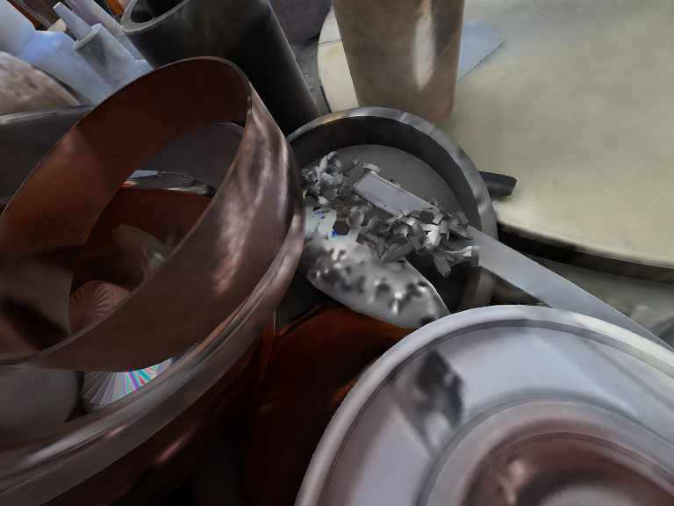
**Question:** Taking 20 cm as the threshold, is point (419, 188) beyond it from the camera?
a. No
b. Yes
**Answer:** a. No

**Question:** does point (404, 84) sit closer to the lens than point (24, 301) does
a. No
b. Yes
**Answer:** a. No

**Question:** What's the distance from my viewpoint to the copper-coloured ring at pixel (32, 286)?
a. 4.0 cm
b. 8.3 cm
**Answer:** b. 8.3 cm

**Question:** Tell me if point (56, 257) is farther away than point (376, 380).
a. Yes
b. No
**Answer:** a. Yes

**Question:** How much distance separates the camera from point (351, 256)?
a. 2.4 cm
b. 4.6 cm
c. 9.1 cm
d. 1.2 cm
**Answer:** c. 9.1 cm

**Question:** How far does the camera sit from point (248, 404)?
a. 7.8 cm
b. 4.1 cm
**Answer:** a. 7.8 cm

